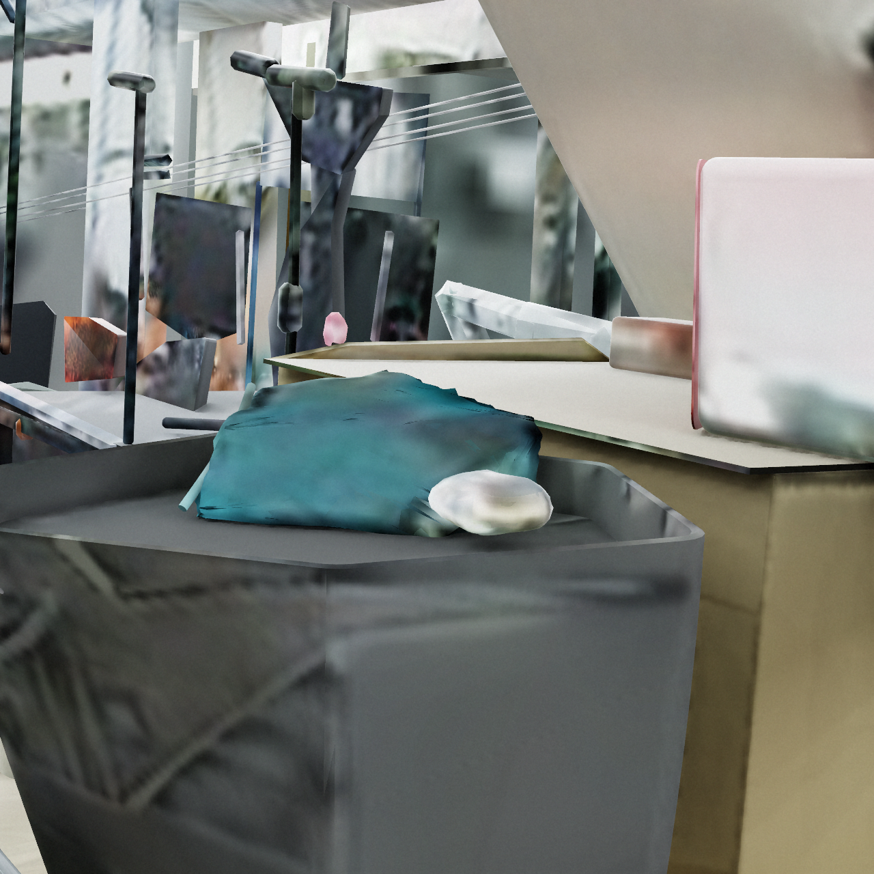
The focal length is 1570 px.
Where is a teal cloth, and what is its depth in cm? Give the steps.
Location: (375, 439)
Endpoints: (214, 438), (538, 463)
Size in the image = √((538 − 214)² + (463 − 438)²) = 325 px
True size ≈ 19.3 cm
Distance = focal length × true size ÷ size in the image = 1570 × 19.3 ÷ 325 = 93.2 cm
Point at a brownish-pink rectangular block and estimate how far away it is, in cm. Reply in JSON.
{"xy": [674, 347], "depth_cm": 146.1}
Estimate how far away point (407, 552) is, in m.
0.851
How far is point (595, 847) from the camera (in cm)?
76.2
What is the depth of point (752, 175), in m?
0.980
